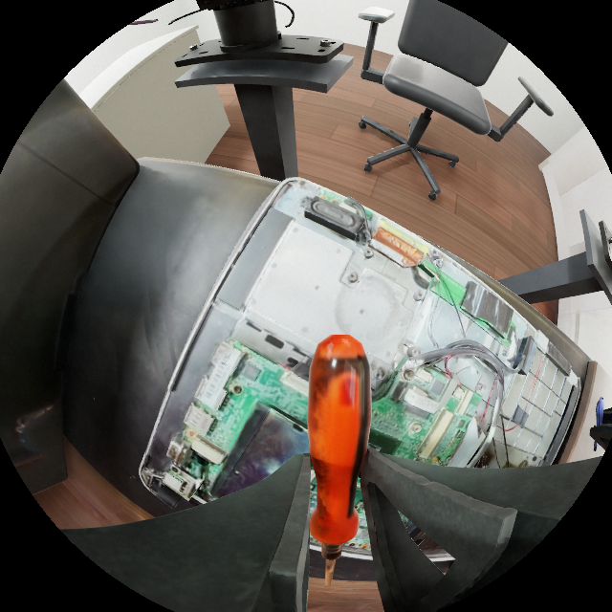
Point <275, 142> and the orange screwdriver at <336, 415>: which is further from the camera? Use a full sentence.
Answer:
In this photo, of point <275, 142> and the orange screwdriver at <336, 415>, the more distant one is point <275, 142>.
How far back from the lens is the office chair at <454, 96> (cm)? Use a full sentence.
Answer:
The camera is separated from the office chair at <454, 96> by 46.4cm.
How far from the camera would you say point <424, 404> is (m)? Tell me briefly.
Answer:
Measured from the camera, point <424, 404> is 0.101m away.
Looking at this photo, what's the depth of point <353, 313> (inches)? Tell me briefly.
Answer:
Looking through the camera, point <353, 313> is about 4.6in away.
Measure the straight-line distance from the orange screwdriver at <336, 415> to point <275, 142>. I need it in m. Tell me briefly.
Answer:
The orange screwdriver at <336, 415> and point <275, 142> are 0.374m apart.
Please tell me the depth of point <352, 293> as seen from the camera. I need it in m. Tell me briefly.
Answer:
Point <352, 293> is at a depth of 0.119m.
